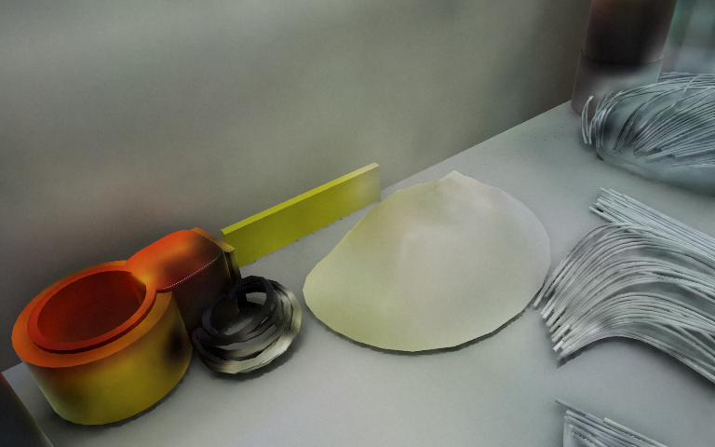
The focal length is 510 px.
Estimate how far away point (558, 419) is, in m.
0.27
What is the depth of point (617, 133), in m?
0.48
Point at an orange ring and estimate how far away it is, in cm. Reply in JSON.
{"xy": [110, 366], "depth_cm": 25.9}
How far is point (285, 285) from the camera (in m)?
0.37
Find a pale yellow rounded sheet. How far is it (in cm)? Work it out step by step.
Pixel: (433, 277)
Opposite edges: (370, 210), (491, 331)
Span in pixels = sqrt((491 - 370)^2 + (331 - 210)^2) = 171 px
Physical span ≈ 11.1 cm
Depth = focal length * physical span / span in pixels = 510 * 11.1 / 171 = 33.1 cm
